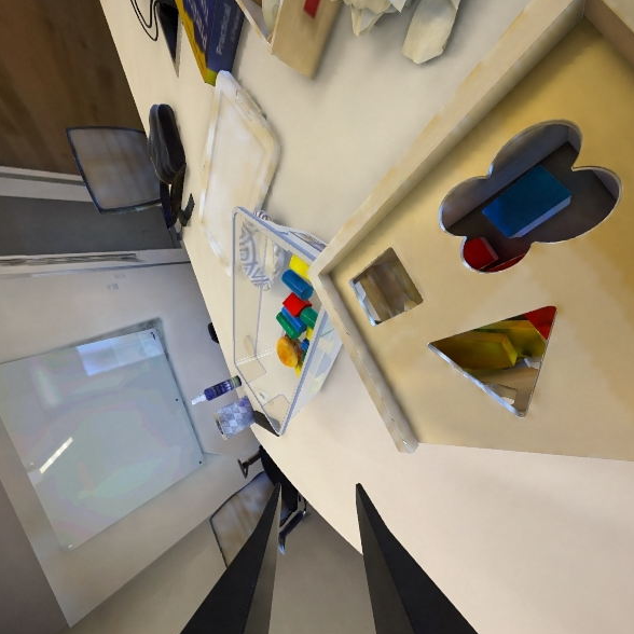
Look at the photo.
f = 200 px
**Along the camera's optical axis, how much farther is the white flat tray at pixel (235, 148) than the blue block at pixel (522, 207) in millimetres? Leave out the unit.**
277

**How big is the depth gap between the point at (357, 462) and the crumpled paper at pixel (422, 44) in millimetres? Leave out the unit.**
203

**How far back from the lens is the point at (200, 221) in millimetres? Leave out the unit.**
565

**Depth reading at the point at (202, 156) in millimetres? Leave out the unit.**
563

**For the point at (485, 292) and the point at (566, 629), which is farther from the camera?**
point at (566, 629)

**Not the pixel distance, the real one: how far is the white flat tray at pixel (235, 148) from the blue block at pixel (522, 207) in millimetres? Leave out the unit.**
465

**For this photo, is the point at (555, 267) or the point at (497, 355) closer to the camera?**
point at (555, 267)

**Can you measure the crumpled paper at pixel (422, 44) to the point at (485, 292) in millimetres? Leave out the unit.**
237

